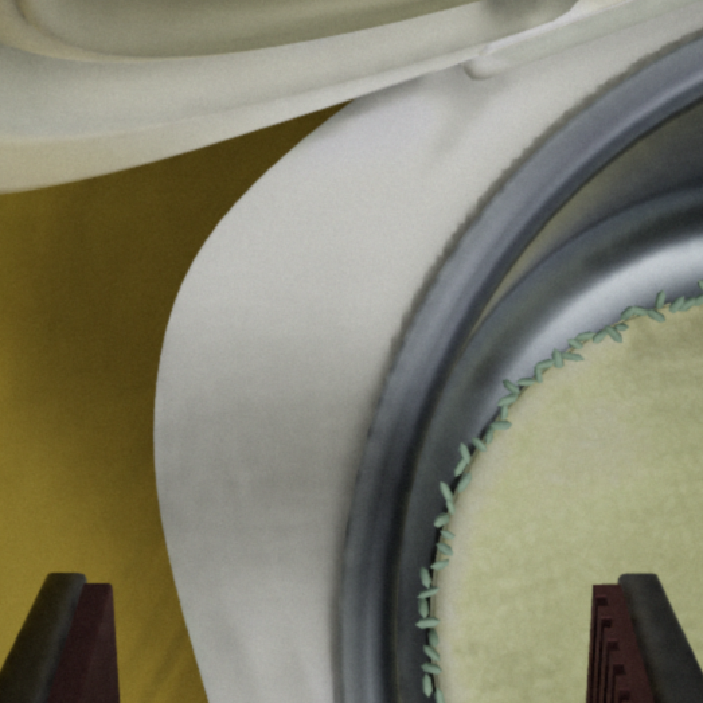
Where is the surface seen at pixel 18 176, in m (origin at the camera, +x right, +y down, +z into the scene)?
(-0.036, -0.019, 0.168)

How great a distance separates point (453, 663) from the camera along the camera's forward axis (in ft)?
1.094

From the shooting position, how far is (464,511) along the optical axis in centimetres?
33.9

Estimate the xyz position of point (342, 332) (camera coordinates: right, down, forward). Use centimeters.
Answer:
(-0.1, -0.3, 24.1)

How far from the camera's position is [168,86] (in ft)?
0.542

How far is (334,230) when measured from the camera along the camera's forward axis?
0.243m

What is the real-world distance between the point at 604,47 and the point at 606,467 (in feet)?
0.391

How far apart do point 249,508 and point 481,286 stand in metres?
0.049

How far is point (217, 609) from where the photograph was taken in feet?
0.776

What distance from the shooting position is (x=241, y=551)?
0.779 feet

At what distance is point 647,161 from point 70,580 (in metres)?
0.153

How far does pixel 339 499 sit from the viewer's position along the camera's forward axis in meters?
0.238

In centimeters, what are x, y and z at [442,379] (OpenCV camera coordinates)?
(1.4, 0.4, 23.7)

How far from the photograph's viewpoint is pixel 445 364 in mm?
237

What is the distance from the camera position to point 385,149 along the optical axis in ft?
0.801
